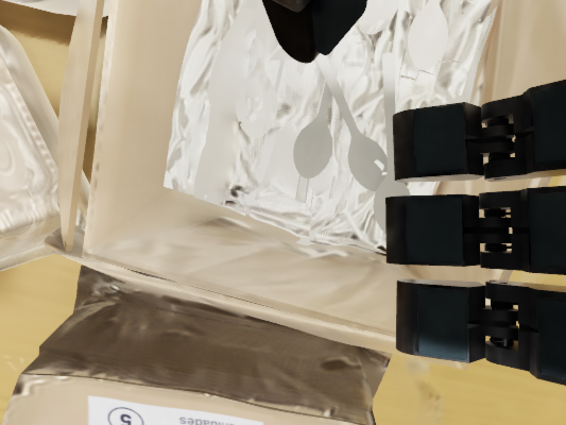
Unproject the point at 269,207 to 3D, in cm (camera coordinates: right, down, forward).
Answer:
(-1.0, -0.3, 25.9)

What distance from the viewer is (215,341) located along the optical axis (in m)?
0.26

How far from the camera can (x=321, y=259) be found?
0.24 m

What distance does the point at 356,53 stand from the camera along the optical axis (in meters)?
0.26

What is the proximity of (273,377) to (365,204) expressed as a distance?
0.14 metres

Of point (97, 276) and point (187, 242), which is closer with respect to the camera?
point (187, 242)

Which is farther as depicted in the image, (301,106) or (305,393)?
(301,106)

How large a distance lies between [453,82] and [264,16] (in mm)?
132

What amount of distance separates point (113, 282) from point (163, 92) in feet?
0.46

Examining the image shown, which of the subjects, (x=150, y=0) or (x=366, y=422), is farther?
(x=366, y=422)

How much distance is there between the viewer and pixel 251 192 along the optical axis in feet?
0.85

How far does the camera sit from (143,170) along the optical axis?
0.21 metres

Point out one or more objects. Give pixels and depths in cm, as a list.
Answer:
- spoon [360, 155]: 25.6 cm

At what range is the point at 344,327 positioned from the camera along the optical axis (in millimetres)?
174

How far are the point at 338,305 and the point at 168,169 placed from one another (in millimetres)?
147

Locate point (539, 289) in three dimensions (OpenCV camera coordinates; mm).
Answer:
(78, 23, 106)

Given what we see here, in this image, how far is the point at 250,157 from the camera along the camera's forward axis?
25.8cm

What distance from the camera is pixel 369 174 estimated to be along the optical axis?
10.12 inches
